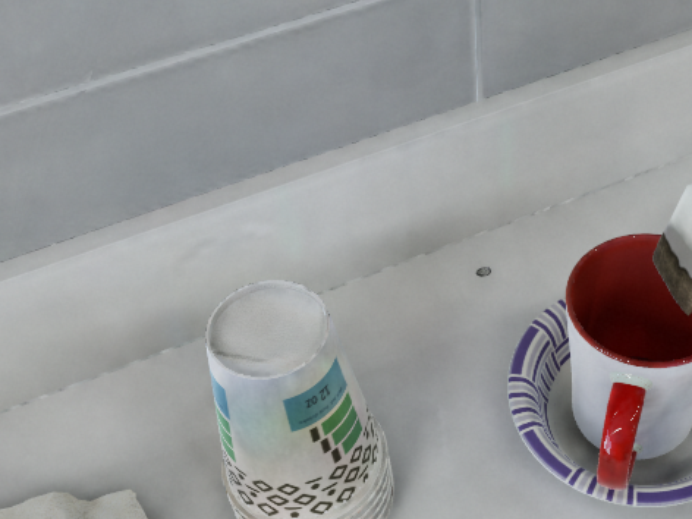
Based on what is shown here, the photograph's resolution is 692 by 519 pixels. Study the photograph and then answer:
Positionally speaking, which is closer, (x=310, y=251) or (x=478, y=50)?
(x=478, y=50)

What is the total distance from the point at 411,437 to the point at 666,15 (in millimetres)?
312

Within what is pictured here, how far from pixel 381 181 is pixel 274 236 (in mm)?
74

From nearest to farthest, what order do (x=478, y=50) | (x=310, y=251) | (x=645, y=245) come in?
(x=645, y=245) → (x=478, y=50) → (x=310, y=251)

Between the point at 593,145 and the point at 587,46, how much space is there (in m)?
0.08

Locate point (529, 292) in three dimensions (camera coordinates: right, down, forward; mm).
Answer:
(120, 22, 724)

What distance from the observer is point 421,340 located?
70.9cm

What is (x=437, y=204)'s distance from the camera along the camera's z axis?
28.50 inches

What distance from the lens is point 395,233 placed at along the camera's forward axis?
2.392 feet

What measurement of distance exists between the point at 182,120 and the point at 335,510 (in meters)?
0.23

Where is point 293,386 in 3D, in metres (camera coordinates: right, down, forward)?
(-0.023, 0.058, 0.520)

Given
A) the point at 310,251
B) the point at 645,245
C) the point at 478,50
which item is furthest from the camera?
the point at 310,251

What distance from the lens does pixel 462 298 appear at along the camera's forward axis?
2.386ft

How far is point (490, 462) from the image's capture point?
647 millimetres

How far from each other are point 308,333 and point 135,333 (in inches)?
8.09

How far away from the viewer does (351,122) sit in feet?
2.18

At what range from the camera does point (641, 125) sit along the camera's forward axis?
743 mm

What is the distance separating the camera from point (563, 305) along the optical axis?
665mm

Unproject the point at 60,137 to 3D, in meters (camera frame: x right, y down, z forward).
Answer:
(-0.147, -0.064, 0.600)

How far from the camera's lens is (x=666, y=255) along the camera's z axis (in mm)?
527

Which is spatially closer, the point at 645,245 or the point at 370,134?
the point at 645,245

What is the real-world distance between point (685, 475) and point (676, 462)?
0.01 m
